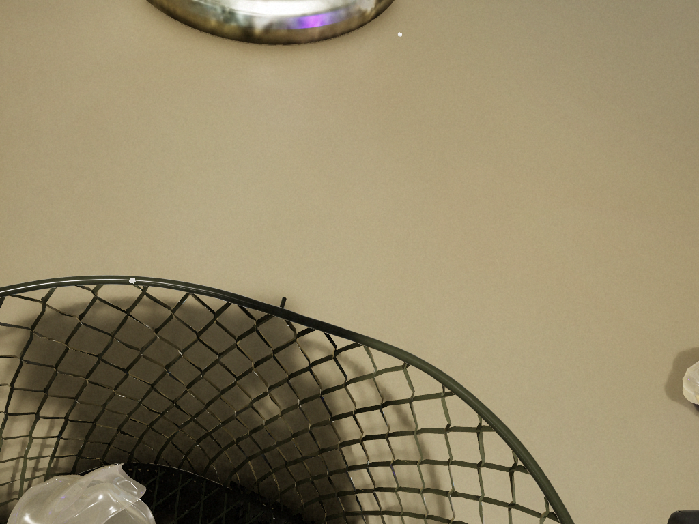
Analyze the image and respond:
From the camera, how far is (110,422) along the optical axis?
258 mm

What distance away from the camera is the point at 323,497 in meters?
0.23

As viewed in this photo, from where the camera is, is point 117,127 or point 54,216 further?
point 117,127

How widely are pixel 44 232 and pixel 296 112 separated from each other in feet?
0.45

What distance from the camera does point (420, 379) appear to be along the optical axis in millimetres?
284

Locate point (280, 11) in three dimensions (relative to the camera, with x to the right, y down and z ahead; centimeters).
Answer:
(-3.7, -13.3, 35.6)

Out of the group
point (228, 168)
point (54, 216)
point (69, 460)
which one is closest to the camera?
point (69, 460)

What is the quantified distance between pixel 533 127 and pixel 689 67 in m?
0.12

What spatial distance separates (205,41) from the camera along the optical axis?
365mm

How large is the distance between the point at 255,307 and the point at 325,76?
0.710ft

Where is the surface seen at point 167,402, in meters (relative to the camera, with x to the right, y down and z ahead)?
(-0.072, 0.056, 0.264)

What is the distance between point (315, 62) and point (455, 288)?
0.15 m

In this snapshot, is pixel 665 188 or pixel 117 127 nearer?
pixel 117 127

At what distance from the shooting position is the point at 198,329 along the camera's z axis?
0.924 feet

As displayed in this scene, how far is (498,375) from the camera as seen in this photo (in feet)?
0.95

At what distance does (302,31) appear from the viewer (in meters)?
0.36

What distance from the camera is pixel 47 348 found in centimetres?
26.9
